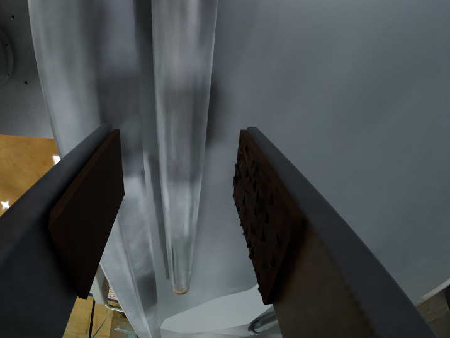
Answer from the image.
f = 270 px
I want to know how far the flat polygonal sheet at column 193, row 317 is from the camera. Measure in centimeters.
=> 37.7
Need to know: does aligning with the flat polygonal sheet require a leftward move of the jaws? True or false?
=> false
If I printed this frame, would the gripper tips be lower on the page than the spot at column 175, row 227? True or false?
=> false
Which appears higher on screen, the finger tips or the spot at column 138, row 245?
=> the finger tips
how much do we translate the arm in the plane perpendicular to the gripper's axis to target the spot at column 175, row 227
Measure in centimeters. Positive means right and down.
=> [-0.4, 5.6]
